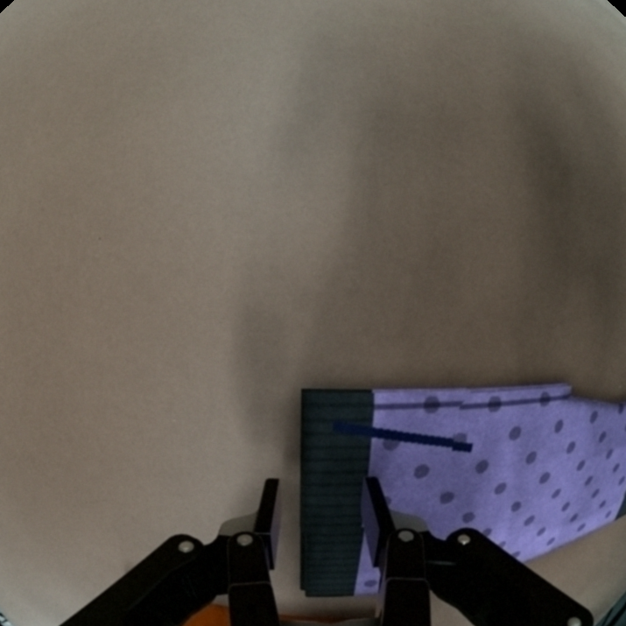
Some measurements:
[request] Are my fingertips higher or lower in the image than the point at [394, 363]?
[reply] In the image, the fingertips appear lower than the point at [394, 363].
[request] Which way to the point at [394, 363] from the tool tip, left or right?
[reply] For the point at [394, 363], it's right.
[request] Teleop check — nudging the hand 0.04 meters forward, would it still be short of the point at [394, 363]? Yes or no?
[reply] no
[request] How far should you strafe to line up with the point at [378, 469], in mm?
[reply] 28 millimeters to the right or so.
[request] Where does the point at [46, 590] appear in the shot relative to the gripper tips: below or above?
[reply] The point at [46, 590] appears below the gripper tips in the shot.
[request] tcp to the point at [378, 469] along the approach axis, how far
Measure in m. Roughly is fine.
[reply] Something like 0.01 meters.
